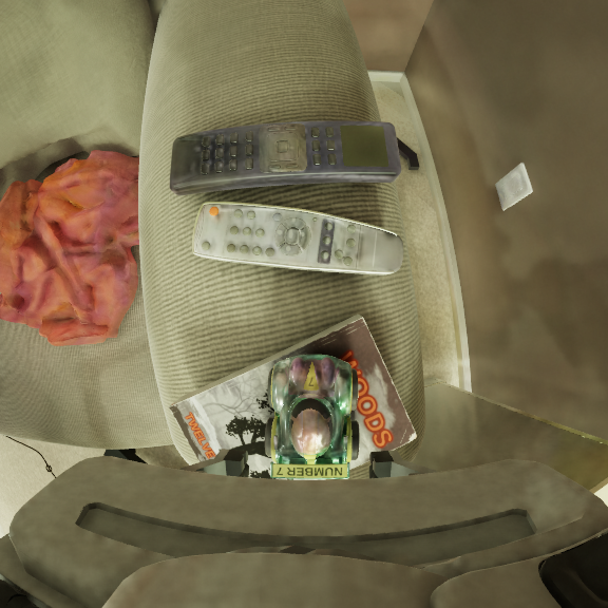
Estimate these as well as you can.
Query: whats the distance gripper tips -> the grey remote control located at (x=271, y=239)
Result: Around 6.3in
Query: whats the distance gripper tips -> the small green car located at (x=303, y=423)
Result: Around 1.0in
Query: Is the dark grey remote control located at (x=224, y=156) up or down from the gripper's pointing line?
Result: Up
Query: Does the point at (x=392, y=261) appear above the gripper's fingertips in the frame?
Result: Yes
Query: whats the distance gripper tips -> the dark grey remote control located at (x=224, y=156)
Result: Around 9.1in
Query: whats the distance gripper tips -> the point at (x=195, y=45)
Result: Around 16.6in
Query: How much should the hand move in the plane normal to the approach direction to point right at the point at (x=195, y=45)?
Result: Left: 5.3in, up: 15.3in
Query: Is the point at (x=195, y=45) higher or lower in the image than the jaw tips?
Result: Higher
